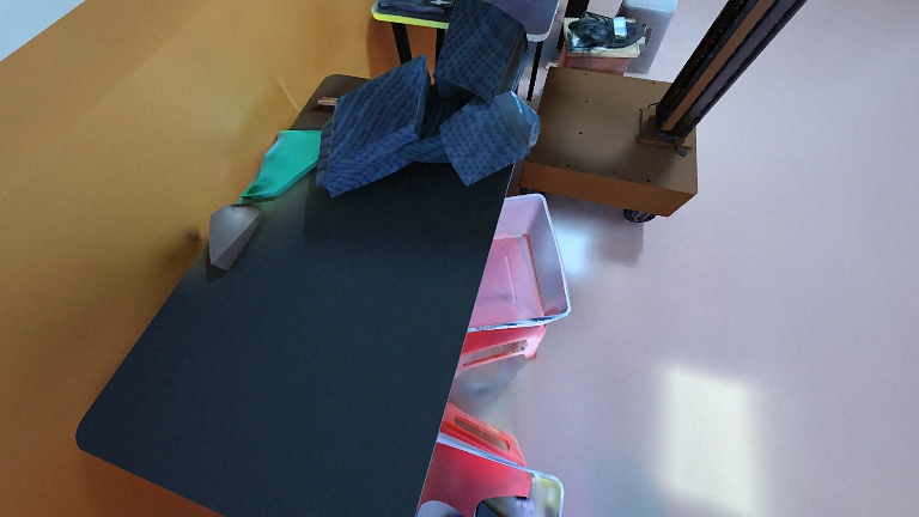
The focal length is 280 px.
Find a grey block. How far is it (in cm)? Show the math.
Location: (231, 239)
Edge pixels: (210, 257), (245, 203)
Span in the image = √((245 - 210)² + (257 - 203)²) = 64 px
Actual span ≈ 11.4 cm
Distance = focal length · actual span / span in the image = 280 · 11.4 / 64 = 49.9 cm
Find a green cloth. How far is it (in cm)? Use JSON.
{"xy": [293, 158], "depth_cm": 56.0}
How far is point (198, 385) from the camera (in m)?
0.41
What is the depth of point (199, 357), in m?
0.42
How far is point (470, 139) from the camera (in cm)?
43.1
